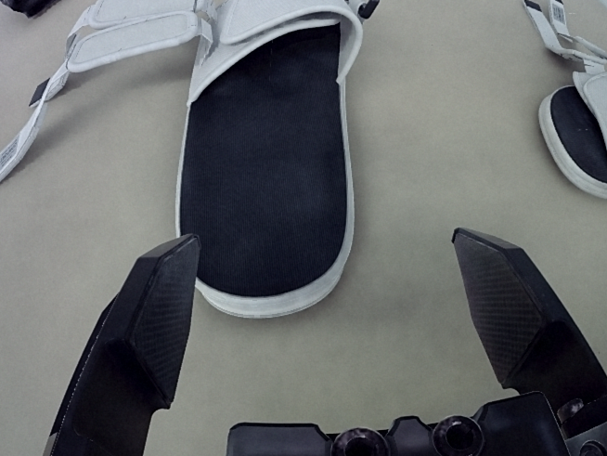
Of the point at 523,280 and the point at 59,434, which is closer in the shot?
the point at 59,434

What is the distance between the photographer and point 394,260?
16.3cm

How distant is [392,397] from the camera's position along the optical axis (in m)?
0.137

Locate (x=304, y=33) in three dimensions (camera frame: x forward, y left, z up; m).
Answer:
(0.196, 0.000, 0.128)

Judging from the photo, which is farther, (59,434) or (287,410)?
(287,410)

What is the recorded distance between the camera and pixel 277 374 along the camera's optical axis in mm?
141

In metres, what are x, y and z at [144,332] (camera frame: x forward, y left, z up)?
(0.061, 0.032, -0.021)

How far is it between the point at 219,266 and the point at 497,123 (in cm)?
20.7

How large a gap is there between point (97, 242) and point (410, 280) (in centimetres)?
16.8

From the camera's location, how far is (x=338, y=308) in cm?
15.3

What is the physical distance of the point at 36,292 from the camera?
0.150 metres

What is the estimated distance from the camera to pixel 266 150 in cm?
15.6

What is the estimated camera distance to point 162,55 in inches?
8.76

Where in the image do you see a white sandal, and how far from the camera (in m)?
(275, 146), 0.157 m

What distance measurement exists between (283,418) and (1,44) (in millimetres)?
511

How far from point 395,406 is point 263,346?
68mm

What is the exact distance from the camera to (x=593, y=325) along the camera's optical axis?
0.148 metres

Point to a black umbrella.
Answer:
(25,0)

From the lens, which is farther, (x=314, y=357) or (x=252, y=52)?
(x=252, y=52)
